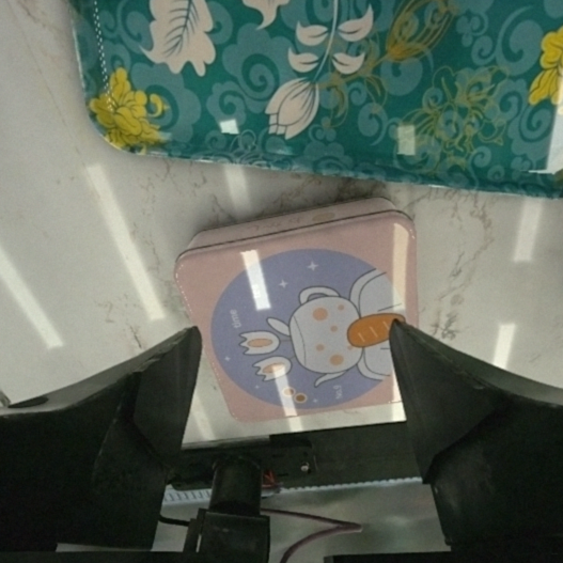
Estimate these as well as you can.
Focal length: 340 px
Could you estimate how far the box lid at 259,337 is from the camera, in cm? 27.9 cm
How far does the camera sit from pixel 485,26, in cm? 23.3 cm
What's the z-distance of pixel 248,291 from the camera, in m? 0.260 m
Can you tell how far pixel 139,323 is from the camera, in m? 0.350 m
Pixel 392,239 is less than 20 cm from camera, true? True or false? false
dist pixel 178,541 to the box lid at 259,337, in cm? 49.1 cm
